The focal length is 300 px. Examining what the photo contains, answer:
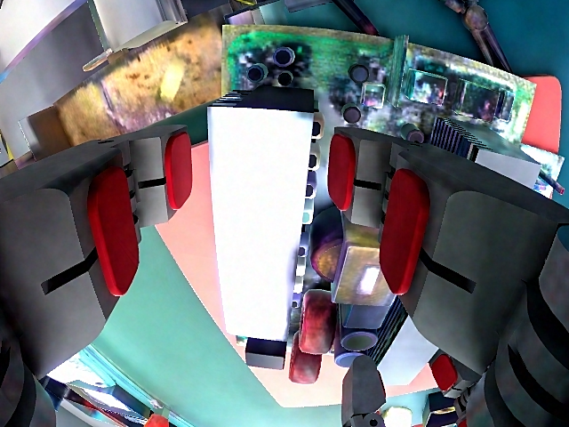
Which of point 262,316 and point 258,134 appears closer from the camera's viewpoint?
point 258,134

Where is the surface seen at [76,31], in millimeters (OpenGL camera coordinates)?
(-759, 662, -740)

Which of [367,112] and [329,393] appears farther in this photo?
[329,393]

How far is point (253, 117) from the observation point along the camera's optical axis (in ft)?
0.410

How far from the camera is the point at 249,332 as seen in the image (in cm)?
21.2

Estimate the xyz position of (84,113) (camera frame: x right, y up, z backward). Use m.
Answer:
(-0.381, 0.191, -0.451)

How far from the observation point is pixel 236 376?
1.418ft

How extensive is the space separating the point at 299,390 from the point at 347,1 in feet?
1.630

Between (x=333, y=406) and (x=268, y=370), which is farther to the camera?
(x=333, y=406)

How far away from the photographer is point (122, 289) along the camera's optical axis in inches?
2.51

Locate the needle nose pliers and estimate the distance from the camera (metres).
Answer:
(470,17), 0.140 metres

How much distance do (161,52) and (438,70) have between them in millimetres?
409

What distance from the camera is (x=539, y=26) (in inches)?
5.36

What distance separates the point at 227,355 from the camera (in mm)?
394

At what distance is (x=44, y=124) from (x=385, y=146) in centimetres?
61.3

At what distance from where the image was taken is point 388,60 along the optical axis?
0.535 ft

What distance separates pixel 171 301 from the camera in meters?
0.337

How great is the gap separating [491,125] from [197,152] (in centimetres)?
22.4
